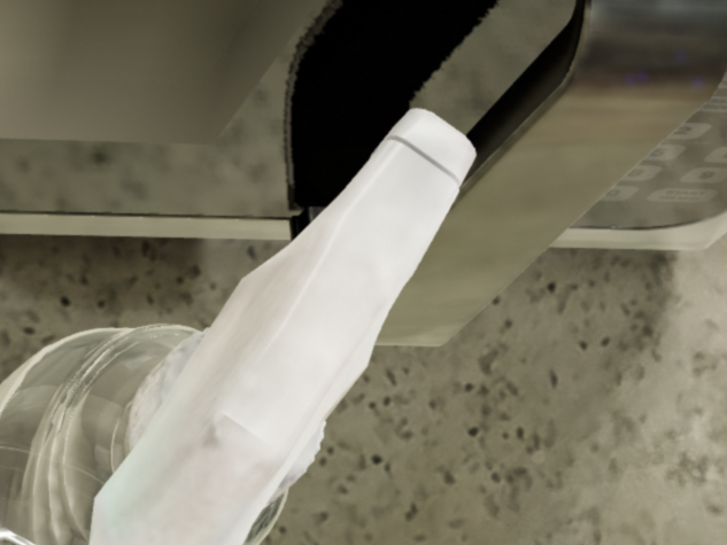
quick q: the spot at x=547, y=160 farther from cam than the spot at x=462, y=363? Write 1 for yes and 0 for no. 0
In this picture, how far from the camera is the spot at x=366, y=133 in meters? Looks like 0.708 meters.
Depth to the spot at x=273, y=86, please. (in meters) Around 0.674 meters.
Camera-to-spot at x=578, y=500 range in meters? Around 0.820 meters.
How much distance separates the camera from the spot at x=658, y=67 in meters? Estimated at 0.582 meters.
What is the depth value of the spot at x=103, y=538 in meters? Somewhere near 0.517 meters.
